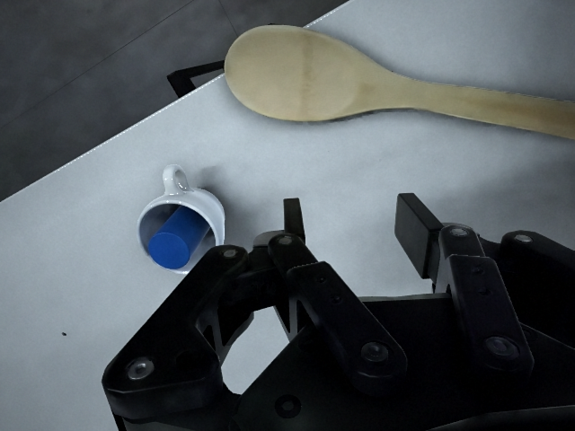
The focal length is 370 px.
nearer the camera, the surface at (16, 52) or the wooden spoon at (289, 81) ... The wooden spoon at (289, 81)
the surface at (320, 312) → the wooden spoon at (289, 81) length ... 0.201 m
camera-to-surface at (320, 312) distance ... 0.086 m
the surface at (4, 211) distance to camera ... 0.337 m
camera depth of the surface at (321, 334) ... 0.087 m
